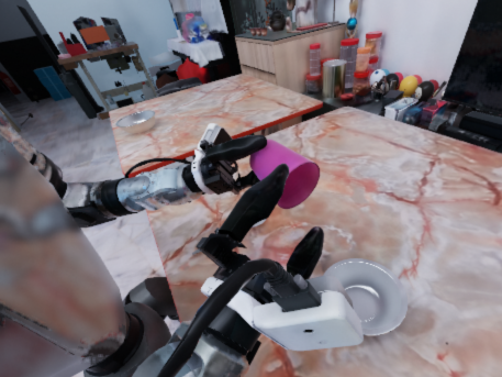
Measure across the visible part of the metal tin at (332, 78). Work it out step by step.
Actual size ≈ 14.3 cm
Edges: (322, 78), (346, 78)
Size in the image = 346 - 322 = 24 px
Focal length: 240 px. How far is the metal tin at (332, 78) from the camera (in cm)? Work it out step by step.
Distance from the camera = focal length · actual size / size in the image = 240 · 14.3 / 24 = 143.0 cm
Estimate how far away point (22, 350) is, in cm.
19.5
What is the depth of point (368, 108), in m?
1.355
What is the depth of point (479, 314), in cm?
35.4
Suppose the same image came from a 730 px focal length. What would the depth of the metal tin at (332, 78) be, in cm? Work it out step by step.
Distance from the camera = focal length · actual size / size in the image = 730 · 14.3 / 24 = 435.0 cm
